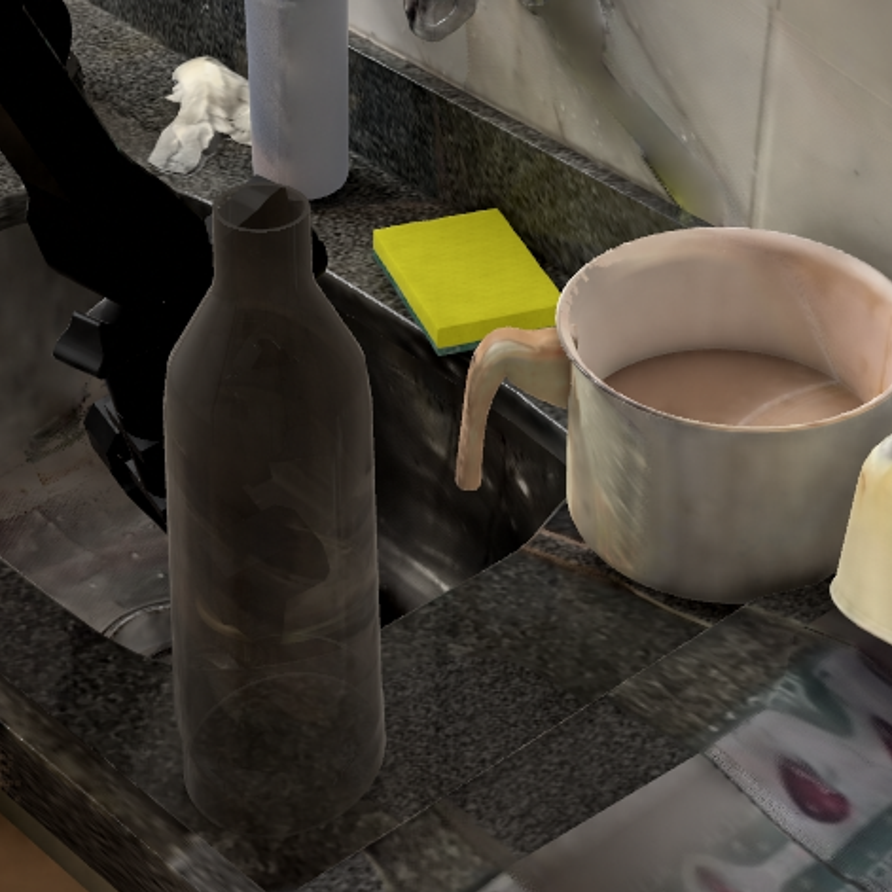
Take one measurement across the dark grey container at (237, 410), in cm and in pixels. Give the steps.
True size ~ 8.1 cm
Edge pixels: (167, 514), (374, 505)
Apparent size = sqrt((374 - 167)**2 + (514 - 505)**2) = 207 px
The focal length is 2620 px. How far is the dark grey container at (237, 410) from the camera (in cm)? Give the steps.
Distance = focal length * true size / apparent size = 2620 * 8.1 / 207 = 102.5 cm
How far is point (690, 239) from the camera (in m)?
1.272
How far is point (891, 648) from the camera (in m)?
1.167
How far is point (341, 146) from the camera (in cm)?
149.2
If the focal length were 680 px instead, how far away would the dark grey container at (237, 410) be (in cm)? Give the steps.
Distance = focal length * true size / apparent size = 680 * 8.1 / 207 = 26.6 cm
